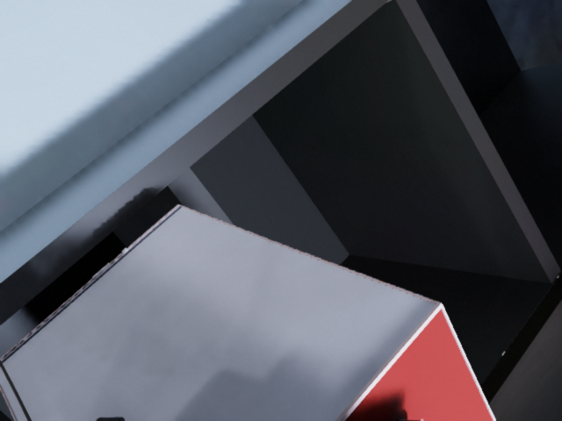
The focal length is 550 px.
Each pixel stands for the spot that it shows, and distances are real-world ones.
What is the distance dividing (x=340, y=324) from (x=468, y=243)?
1.454 feet

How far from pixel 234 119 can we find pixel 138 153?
0.092 meters

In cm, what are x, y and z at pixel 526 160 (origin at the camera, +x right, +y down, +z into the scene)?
(31.9, -6.6, 72.0)

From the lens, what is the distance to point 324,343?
15.8cm

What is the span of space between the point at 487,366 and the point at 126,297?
1.193 ft

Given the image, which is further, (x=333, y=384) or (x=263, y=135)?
(x=263, y=135)

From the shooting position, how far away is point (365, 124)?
21.86 inches

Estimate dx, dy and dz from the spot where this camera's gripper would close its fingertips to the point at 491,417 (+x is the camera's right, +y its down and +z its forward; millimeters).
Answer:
(72, 1, 17)

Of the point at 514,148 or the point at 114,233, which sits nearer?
the point at 114,233

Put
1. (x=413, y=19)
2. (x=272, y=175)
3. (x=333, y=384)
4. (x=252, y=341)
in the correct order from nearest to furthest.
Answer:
(x=333, y=384) → (x=252, y=341) → (x=413, y=19) → (x=272, y=175)

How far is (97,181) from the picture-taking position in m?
0.413

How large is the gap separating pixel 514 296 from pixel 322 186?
0.888ft

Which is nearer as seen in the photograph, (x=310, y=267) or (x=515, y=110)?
(x=310, y=267)

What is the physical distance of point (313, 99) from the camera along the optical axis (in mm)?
591

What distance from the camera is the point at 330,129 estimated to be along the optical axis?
0.606m

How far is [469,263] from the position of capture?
0.592m

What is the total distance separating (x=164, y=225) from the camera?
0.881 feet

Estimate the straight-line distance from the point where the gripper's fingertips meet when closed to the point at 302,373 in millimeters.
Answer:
23

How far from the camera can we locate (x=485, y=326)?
523 mm

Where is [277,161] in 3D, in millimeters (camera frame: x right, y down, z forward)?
(-4, -65, 735)

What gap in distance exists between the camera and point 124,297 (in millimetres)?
234

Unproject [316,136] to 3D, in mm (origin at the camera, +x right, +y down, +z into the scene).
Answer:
(41, -85, 637)

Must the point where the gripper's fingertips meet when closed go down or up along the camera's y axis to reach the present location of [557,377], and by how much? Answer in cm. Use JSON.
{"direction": "down", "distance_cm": 8.5}

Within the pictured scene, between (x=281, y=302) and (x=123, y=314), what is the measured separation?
7.8 cm

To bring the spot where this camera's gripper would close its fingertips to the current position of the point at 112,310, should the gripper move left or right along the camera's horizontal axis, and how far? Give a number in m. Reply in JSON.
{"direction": "left", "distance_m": 0.064}

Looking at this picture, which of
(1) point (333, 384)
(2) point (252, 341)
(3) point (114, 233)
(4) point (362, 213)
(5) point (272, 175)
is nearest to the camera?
(1) point (333, 384)

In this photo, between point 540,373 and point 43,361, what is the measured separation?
1.378 feet
